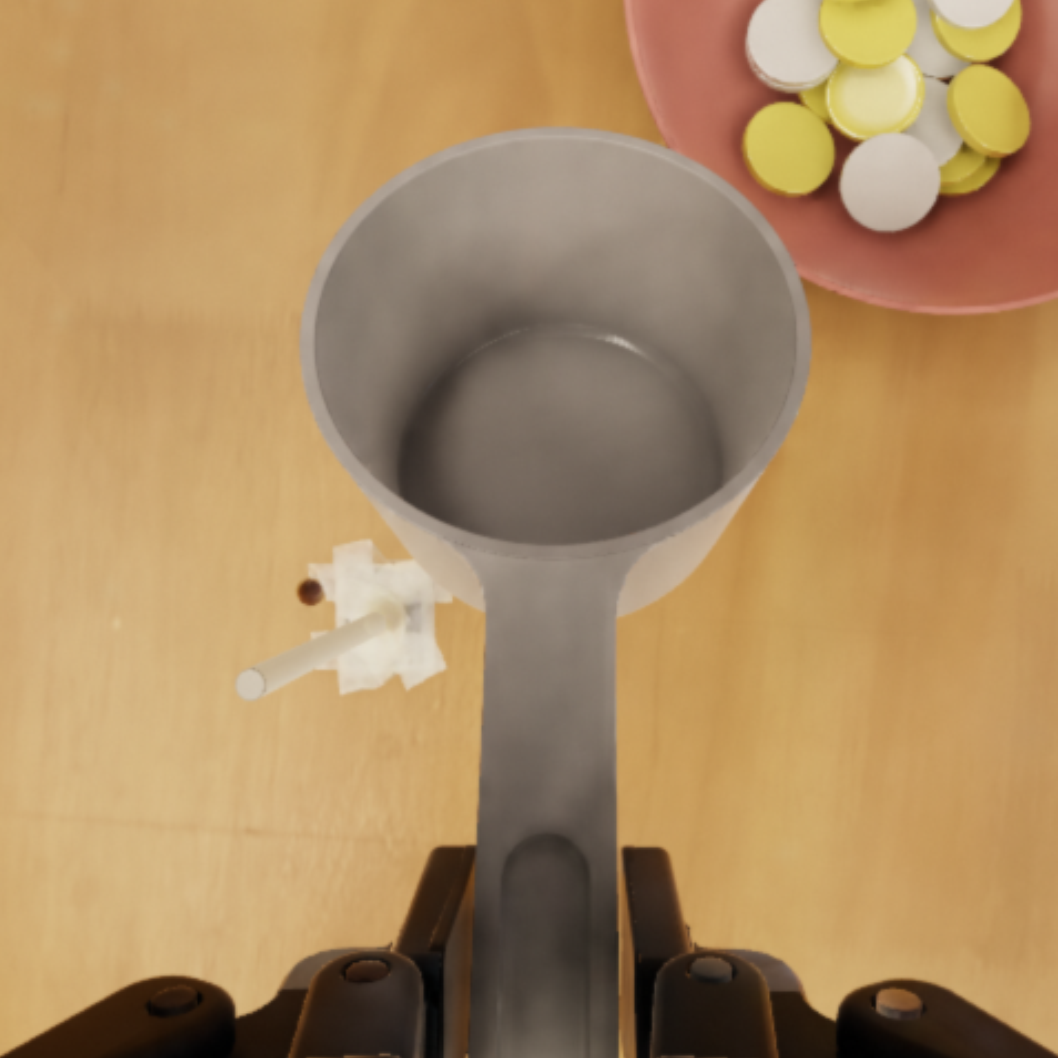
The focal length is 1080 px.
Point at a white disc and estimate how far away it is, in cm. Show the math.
Location: (903, 165)
Edge pixels: (841, 182), (939, 182)
Apparent size = 939 - 841 = 98 px
Physical size ≈ 2.9 cm
Depth = focal length * physical size / apparent size = 1080 * 2.9 / 98 = 32.0 cm
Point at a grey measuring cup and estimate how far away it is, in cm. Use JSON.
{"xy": [624, 309], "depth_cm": 23.7}
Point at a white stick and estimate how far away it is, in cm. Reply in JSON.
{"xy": [358, 633], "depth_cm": 31.7}
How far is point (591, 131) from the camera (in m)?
0.201
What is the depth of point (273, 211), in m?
0.340
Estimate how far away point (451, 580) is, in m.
0.195
